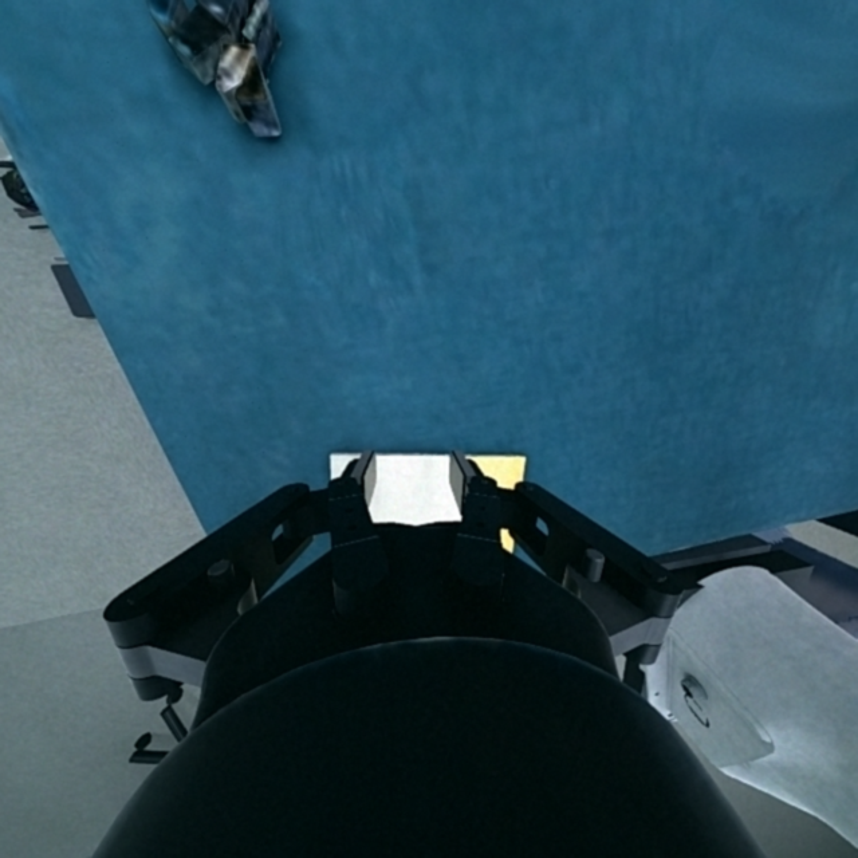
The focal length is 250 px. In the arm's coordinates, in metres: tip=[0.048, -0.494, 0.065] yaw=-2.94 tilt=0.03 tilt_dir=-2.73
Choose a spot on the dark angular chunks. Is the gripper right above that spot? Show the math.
Dark angular chunks: at (212, 34)
Spot straight below the gripper: (410, 441)
Offset right in the picture ~ -0.097 m
Offset up in the picture ~ 0.209 m
Picture right, in the arm's axes = (cos(yaw), sin(yaw)) = (cos(-2.94), sin(-2.94)) = (-0.980, -0.200)
Picture up, in the arm's axes = (-sin(yaw), cos(yaw)) = (0.200, -0.980)
Move = offset right * picture right + offset up * picture up = -0.097 * (-0.980, -0.200) + 0.209 * (0.200, -0.980) = (0.137, -0.185) m
Target = tip + move = (0.048, -0.494) + (0.137, -0.185) = (0.185, -0.679) m
Length of the move = sqrt(0.137**2 + (-0.185)**2) = 0.230 m
Lined up (within 0.02 m)? 0.230 >= 0.02, so no
